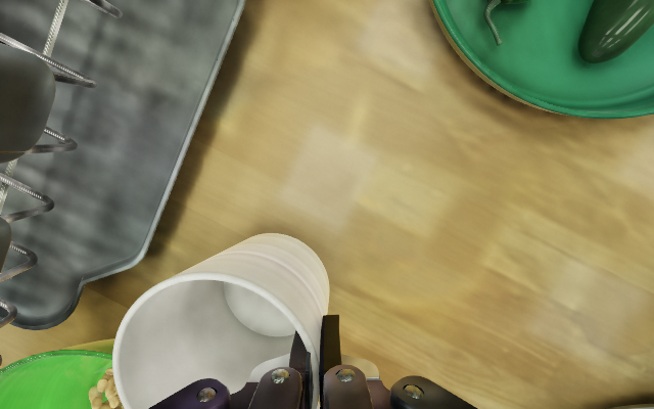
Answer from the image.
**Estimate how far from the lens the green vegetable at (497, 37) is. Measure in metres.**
0.169 m

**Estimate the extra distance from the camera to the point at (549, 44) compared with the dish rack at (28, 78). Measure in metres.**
0.067 m

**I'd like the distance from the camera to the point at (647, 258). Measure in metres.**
0.194 m

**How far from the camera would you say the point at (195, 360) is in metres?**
0.156 m

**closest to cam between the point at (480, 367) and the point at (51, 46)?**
the point at (51, 46)

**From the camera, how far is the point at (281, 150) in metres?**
0.204 m

